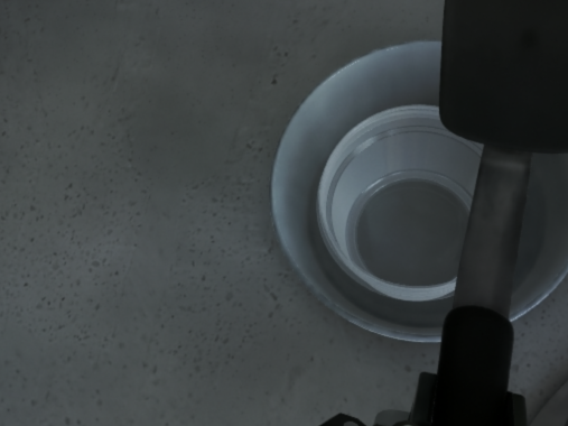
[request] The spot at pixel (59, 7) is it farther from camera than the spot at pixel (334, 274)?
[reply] Yes.
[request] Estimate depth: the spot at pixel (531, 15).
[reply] About 28.6 centimetres from the camera.
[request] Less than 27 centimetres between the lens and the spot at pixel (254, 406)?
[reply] No.
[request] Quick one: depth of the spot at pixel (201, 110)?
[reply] Estimated at 52.3 centimetres.
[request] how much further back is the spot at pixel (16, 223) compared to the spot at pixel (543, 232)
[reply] It's 7.4 centimetres deeper.
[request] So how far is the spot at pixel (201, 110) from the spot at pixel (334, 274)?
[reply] roughly 15.7 centimetres
